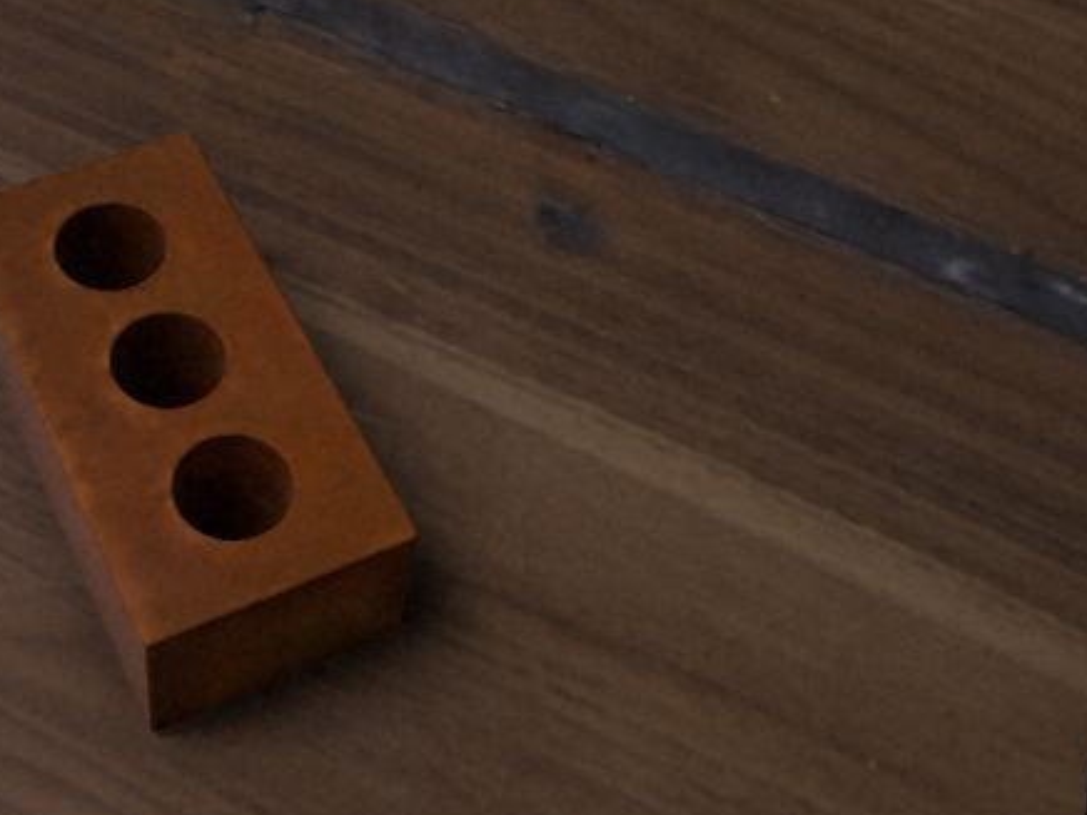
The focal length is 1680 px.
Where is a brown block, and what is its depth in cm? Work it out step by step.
Position in the image: (143, 400)
Edge pixels: (78, 164), (301, 670)
Size in the image = sqrt((301 - 78)^2 + (670 - 164)^2) = 553 px
Real size ≈ 10.4 cm
Distance from the camera = focal length * real size / size in the image = 1680 * 10.4 / 553 = 31.6 cm
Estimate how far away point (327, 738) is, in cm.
30.0
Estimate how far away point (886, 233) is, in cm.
37.0
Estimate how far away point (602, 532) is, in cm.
32.6
